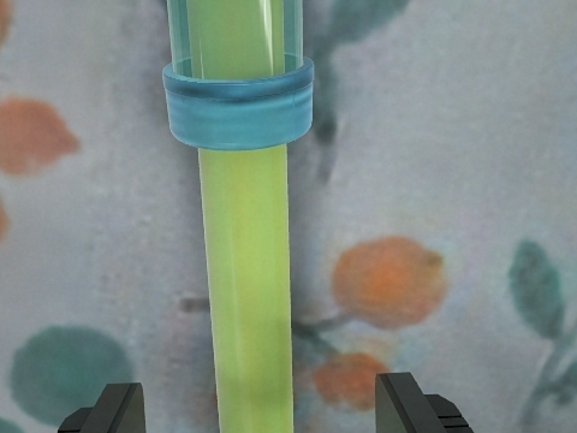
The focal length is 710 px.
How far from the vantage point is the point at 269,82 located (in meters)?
0.13

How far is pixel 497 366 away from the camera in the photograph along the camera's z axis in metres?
0.20

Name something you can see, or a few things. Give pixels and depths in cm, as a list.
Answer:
- blue green toy water gun (242, 120): 13.2 cm

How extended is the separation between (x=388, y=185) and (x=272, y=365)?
0.05 m

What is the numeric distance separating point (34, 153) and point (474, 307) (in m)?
0.12

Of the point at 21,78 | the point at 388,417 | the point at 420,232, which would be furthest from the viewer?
the point at 420,232

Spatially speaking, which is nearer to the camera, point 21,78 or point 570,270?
point 21,78

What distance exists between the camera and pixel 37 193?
17.0 centimetres

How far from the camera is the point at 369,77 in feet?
0.54

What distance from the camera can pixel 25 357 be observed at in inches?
7.43

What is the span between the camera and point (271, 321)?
0.16 m

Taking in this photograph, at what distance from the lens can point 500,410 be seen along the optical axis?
7.98 inches

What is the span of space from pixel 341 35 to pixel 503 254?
70 millimetres

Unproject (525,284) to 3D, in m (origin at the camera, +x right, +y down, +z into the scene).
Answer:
(0.061, 0.017, 0.187)

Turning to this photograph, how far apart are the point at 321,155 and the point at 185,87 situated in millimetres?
47

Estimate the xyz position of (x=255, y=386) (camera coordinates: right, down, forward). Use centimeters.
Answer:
(-0.8, 3.9, 16.4)

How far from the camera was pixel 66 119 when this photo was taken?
6.42 inches
